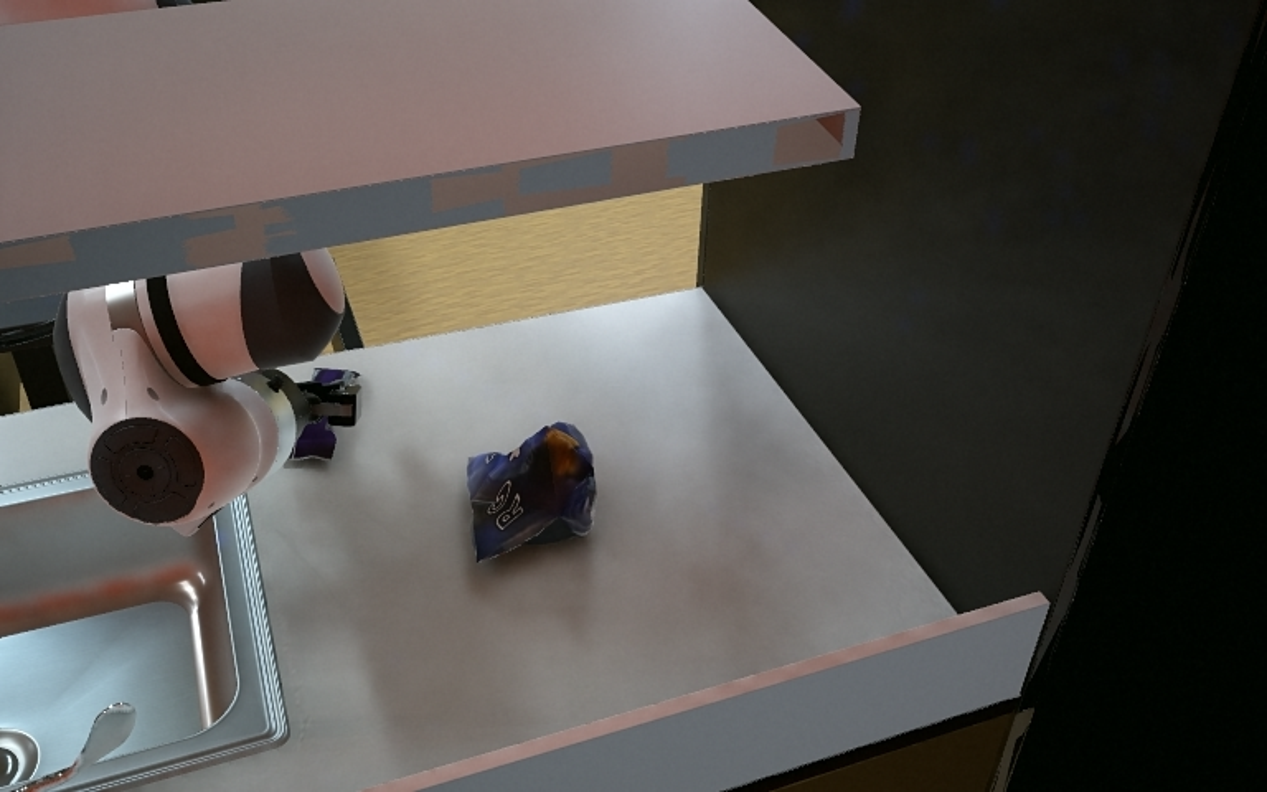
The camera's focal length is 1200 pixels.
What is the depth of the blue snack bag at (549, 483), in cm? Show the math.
Real size: about 10.9 cm
Edge pixels: (471, 503), (593, 473)
Apparent size = sqrt((593 - 471)^2 + (503 - 473)^2) = 126 px
Depth = focal length * real size / apparent size = 1200 * 10.9 / 126 = 103.8 cm
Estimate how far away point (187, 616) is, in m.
1.095
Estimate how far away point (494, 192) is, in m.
0.524
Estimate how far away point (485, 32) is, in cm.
58.7
